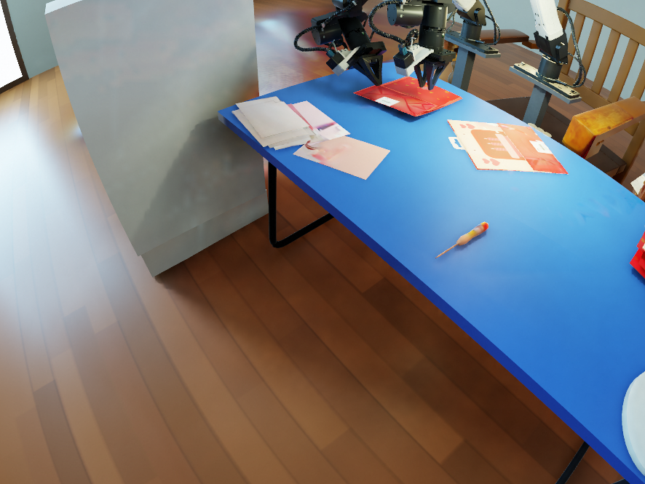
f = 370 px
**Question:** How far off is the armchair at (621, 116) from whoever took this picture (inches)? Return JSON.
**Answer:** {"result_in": 32.1}

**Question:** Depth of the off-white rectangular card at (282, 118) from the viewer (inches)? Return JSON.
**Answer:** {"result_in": 29.9}

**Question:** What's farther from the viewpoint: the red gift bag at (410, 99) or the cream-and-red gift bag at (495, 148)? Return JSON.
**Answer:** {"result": "red gift bag"}

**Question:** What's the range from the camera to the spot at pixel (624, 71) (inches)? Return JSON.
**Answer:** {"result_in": 42.0}

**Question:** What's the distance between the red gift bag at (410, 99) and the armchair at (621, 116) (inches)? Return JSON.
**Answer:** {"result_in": 26.8}

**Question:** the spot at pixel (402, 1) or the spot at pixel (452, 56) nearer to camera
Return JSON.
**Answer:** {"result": "spot at pixel (402, 1)"}

